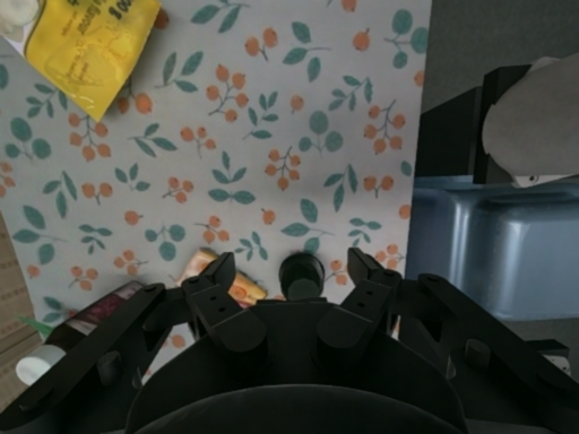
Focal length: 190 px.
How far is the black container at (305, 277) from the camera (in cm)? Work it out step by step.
Actual span ≈ 6.8 cm
Endpoints: (280, 277), (323, 277)
Apparent span = 323 - 280 = 43 px
Depth = focal length · actual span / apparent span = 190 · 6.8 / 43 = 30.0 cm
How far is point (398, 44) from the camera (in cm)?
29.1
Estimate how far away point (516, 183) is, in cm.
31.2
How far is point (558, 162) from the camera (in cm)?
25.0
